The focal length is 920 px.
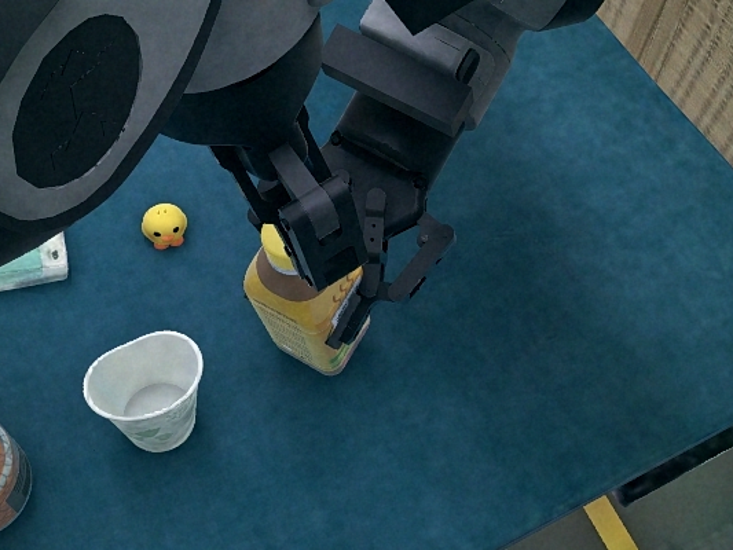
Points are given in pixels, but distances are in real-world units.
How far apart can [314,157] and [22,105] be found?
21.9 cm

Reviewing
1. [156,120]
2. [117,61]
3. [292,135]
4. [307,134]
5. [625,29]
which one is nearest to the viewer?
[117,61]

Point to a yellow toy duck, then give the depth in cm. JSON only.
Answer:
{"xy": [160, 220], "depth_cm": 71.7}

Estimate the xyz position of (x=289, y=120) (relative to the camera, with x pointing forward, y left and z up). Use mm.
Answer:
(317, 27, 53)

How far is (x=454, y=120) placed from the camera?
1.725 feet

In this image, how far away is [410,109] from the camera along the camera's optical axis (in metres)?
0.537

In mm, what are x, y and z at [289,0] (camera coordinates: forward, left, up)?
(253, 21, 75)

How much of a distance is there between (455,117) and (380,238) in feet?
0.321

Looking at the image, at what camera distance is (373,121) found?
574 millimetres

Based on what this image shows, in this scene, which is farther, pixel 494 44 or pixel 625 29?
pixel 625 29

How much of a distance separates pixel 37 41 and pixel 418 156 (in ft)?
1.470

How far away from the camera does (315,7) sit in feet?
0.874

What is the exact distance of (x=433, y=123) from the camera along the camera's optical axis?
1.769ft

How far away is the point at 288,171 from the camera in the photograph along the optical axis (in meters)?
0.327

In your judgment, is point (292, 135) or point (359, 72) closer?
point (292, 135)

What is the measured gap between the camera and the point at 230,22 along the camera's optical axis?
242mm

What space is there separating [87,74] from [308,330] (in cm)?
41.0

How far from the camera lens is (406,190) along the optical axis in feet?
1.940
